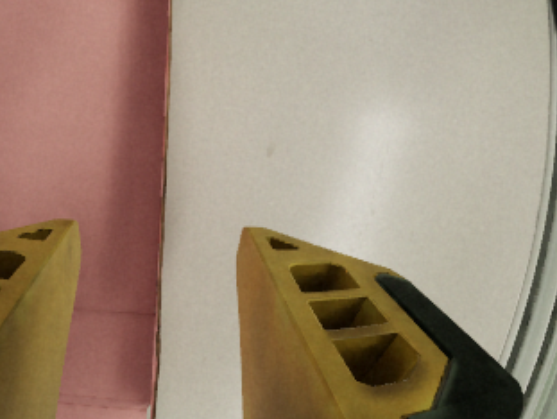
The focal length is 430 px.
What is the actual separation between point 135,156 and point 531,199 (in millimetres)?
227

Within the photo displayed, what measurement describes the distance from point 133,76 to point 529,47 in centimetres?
25.3

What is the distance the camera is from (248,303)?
91 mm

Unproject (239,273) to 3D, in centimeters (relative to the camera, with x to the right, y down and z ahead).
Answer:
(-0.9, 1.5, 10.1)

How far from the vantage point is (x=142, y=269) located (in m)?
0.17

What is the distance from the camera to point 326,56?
0.660 ft

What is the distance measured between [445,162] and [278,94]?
97 mm

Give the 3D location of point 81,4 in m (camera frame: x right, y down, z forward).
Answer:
(-0.089, -0.095, 0.167)

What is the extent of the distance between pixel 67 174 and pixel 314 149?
0.363 feet

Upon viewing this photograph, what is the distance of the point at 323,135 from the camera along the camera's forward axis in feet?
0.65

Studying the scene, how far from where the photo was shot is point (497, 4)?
240 millimetres

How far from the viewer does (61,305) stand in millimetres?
78

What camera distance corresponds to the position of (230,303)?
0.600ft

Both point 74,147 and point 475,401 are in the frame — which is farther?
point 74,147

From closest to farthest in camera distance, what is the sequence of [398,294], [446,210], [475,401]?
1. [475,401]
2. [398,294]
3. [446,210]

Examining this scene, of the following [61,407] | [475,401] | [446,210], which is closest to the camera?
[475,401]

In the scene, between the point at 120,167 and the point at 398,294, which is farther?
the point at 120,167

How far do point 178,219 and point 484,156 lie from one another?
17.0 centimetres

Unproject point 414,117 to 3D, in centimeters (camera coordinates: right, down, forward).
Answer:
(7.2, -4.4, 21.3)

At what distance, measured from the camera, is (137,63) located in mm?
173

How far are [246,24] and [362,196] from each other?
0.324 feet

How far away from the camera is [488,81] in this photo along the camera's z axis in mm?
230

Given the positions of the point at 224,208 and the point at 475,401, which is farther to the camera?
the point at 224,208
